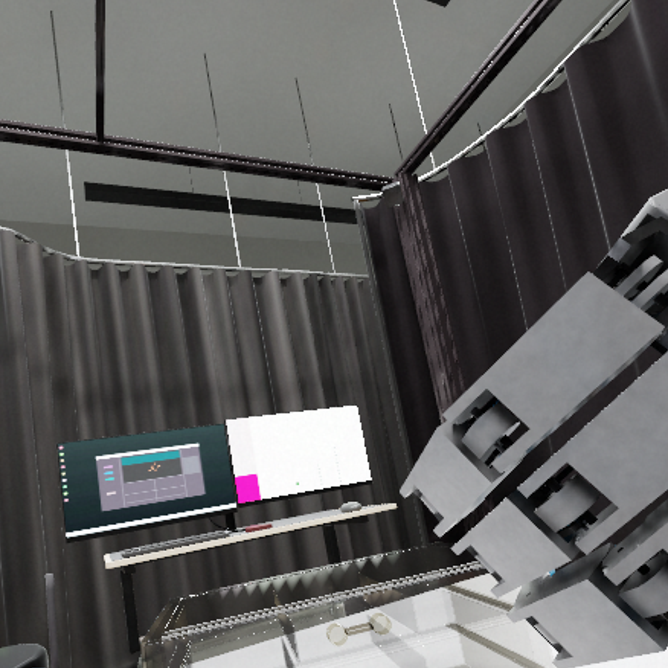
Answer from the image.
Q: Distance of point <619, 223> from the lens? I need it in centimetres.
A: Roughly 157.5 cm.
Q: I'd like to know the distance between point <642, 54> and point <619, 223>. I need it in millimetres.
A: ~471 mm
